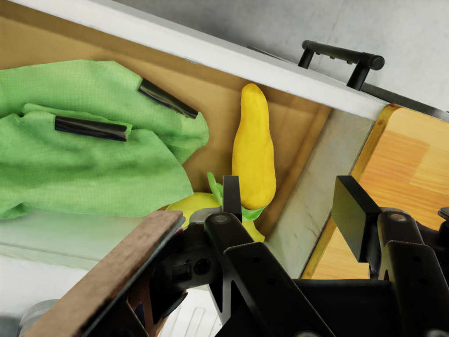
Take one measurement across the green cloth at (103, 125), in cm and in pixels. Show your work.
Physical size ≈ 10.9 cm
Edge pixels: (103, 61), (105, 214)
Size in pixels = sqrt((105 - 103)^2 + (214 - 61)^2) = 153 px
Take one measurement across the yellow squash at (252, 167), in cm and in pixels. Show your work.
Physical size ≈ 11.1 cm
Edge pixels: (247, 84), (256, 218)
Size in pixels = sqrt((256 - 247)^2 + (218 - 84)^2) = 134 px
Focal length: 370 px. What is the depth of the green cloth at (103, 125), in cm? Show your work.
Distance from the camera = focal length * physical size / size in pixels = 370 * 10.9 / 153 = 26.4 cm
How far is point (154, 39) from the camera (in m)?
0.202
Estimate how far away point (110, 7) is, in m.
0.197
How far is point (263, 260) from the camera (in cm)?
9.4
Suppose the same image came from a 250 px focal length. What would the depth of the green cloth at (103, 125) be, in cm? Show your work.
Distance from the camera = focal length * physical size / size in pixels = 250 * 10.9 / 153 = 17.8 cm
